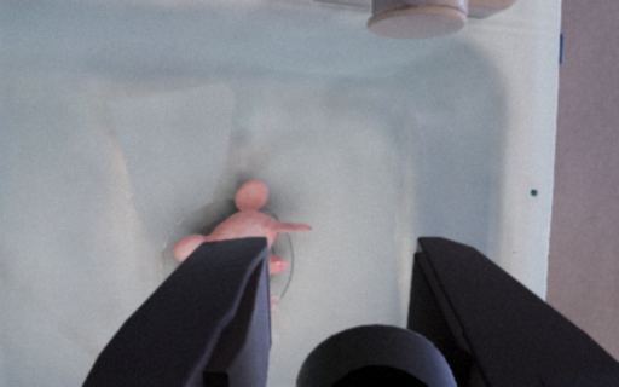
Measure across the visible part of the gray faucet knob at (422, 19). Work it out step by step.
Real span ≈ 2.3 cm
Endpoints: (367, 19), (466, 19)
Apparent span = 466 - 367 = 99 px
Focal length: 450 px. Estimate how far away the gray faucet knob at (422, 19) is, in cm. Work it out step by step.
Depth = focal length * real span / apparent span = 450 * 2.3 / 99 = 10.5 cm
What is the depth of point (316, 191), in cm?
20.9
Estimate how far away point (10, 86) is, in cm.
16.1
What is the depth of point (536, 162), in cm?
18.2
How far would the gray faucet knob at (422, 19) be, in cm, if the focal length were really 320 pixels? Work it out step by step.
Depth = focal length * real span / apparent span = 320 * 2.3 / 99 = 7.4 cm
